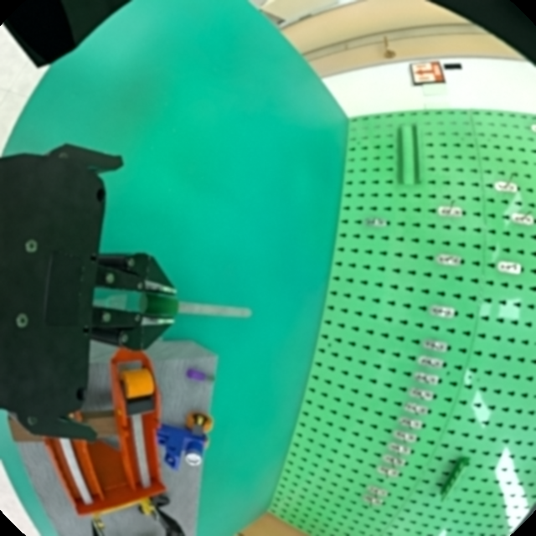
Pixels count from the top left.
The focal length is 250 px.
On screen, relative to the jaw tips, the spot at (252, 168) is higher.
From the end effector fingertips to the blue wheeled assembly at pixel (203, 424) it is 24 centimetres.
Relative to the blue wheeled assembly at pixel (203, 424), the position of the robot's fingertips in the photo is higher.
